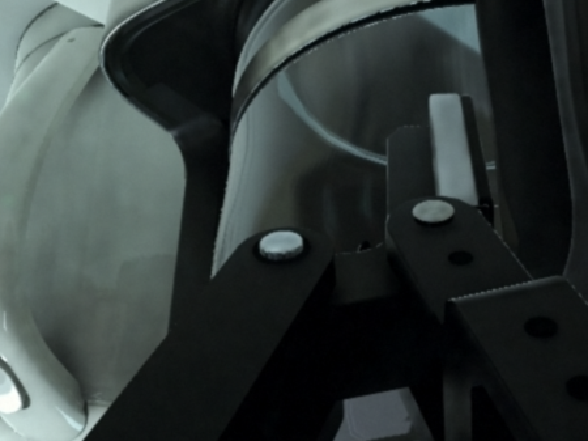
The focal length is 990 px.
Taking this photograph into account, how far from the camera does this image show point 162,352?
10.4 cm

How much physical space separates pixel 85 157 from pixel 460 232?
390mm

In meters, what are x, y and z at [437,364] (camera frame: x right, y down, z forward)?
(0.017, 0.017, 0.122)

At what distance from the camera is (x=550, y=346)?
0.090 metres

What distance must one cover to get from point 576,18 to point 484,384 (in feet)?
0.293

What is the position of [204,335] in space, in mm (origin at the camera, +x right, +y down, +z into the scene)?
(-9, 12, 106)

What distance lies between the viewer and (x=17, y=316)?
41.0cm

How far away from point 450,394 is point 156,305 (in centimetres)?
36.5

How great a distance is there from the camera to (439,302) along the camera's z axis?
0.106 metres

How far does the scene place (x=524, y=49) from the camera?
8.68 inches

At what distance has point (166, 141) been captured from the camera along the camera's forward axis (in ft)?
1.622

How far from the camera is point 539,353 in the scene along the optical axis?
0.089 metres

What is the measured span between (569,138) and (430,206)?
4.9 cm

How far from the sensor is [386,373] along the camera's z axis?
0.399 ft

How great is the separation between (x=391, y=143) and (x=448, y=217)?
0.036 metres

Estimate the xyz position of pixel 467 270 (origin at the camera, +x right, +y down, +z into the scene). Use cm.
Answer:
(1.9, 0.6, 11.1)

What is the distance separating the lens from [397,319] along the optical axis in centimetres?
11.8

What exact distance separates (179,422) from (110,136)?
0.408 m
